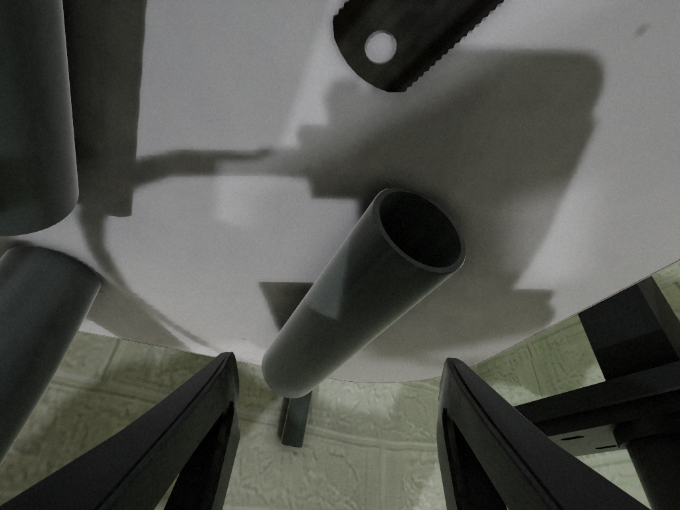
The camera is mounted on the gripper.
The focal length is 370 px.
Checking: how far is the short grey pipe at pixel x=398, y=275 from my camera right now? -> It's roughly 8.2 centimeters from the lens.
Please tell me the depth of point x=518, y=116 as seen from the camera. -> I'd say 7.9 centimeters.
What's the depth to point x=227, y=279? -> Approximately 13.3 centimeters.
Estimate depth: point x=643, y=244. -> 11.0 centimeters.
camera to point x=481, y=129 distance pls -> I'd estimate 8.2 centimeters.
